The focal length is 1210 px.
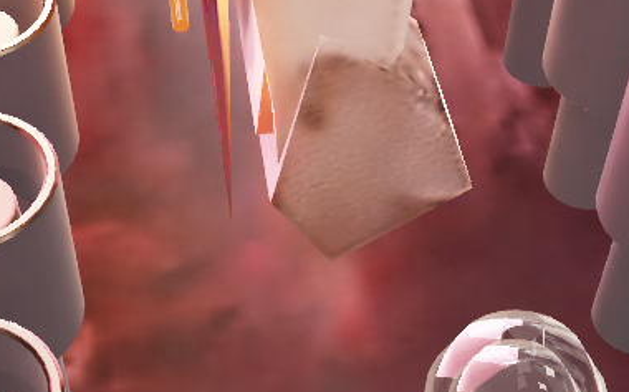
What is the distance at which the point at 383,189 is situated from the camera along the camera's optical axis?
1.005 feet

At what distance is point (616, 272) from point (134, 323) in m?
0.131

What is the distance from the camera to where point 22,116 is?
27.7cm

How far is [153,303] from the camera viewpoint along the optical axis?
0.339 meters

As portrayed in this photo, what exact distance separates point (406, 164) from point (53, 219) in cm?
9.6

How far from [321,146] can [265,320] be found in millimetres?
67

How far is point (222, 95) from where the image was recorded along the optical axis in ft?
1.010

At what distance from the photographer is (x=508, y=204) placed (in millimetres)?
367

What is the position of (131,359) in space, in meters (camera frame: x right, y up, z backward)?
(-0.049, -0.044, -0.327)

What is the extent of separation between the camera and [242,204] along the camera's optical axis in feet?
1.198

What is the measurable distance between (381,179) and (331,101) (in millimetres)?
32

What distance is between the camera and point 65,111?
0.290 metres

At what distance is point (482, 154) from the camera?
0.381m

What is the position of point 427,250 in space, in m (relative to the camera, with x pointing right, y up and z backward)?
(0.033, -0.016, -0.354)

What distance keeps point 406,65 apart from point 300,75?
2.7 cm

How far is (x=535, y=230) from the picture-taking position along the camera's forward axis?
36.0cm

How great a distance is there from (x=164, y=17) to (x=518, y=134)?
130 mm

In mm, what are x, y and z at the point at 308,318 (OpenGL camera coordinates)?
(-2, -34, -337)
